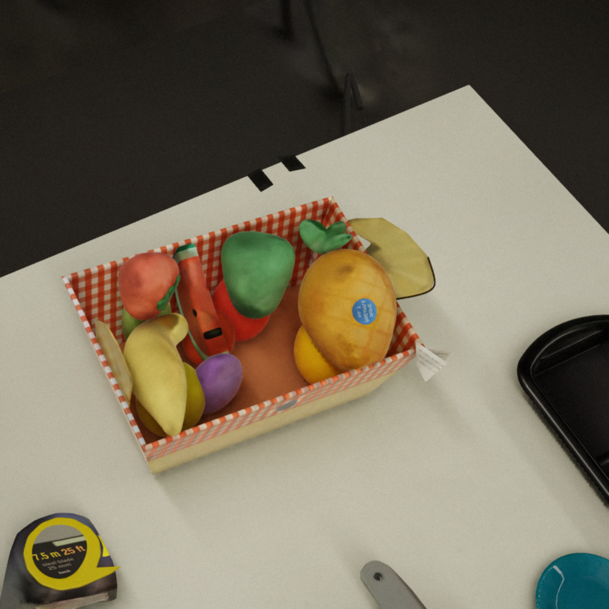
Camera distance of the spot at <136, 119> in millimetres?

2264

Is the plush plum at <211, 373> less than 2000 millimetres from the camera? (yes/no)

Yes.

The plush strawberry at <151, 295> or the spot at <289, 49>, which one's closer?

plush strawberry at <151, 295>

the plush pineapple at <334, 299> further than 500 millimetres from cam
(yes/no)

Yes.

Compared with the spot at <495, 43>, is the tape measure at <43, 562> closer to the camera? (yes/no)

Yes.

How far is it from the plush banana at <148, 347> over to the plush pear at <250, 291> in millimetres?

108

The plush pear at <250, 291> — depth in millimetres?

1014

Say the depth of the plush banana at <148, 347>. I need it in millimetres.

956

